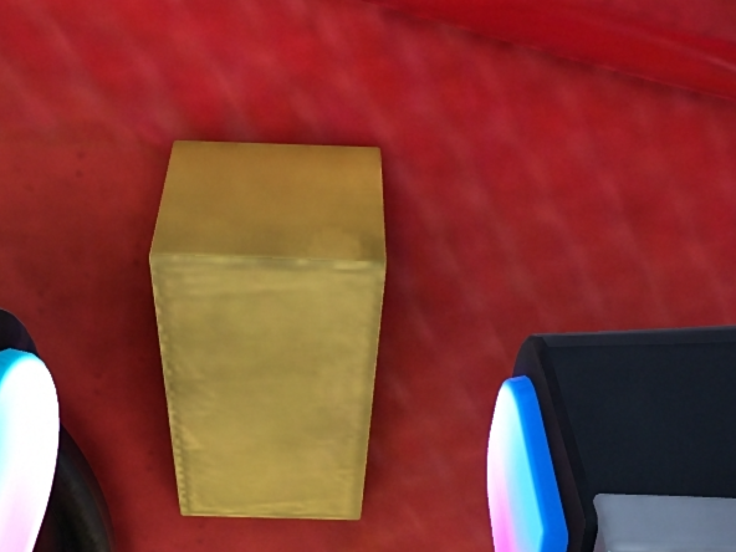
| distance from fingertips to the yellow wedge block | 3.4 cm |
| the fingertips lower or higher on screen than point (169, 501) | Higher |
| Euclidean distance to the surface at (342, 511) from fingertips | 6.9 cm |
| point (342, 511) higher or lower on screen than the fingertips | Lower |
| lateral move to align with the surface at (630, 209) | Right by 5.0 cm |
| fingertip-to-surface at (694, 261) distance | 7.9 cm |
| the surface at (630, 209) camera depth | 15.3 cm |
